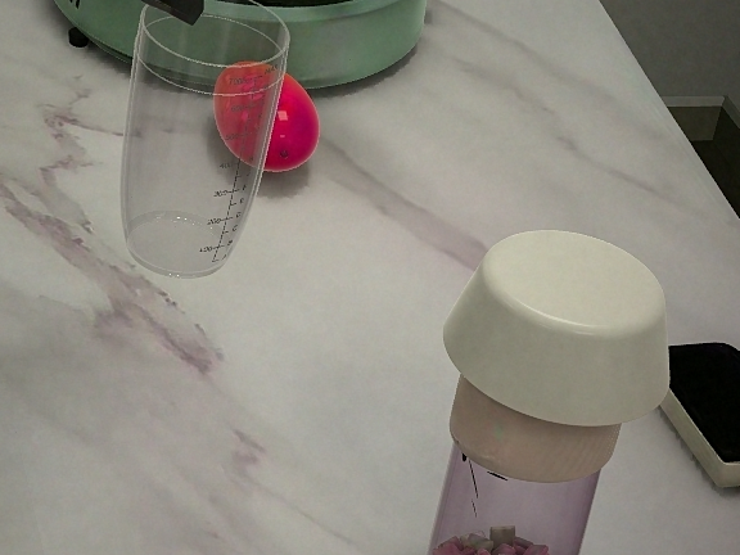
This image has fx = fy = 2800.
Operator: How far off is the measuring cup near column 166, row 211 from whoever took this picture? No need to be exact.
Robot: 1.6 m.
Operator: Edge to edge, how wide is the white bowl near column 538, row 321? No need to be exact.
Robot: 0.1 m.
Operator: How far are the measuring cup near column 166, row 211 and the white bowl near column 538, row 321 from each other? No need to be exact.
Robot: 0.3 m.
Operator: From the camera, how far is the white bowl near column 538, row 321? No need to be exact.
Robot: 1.4 m.
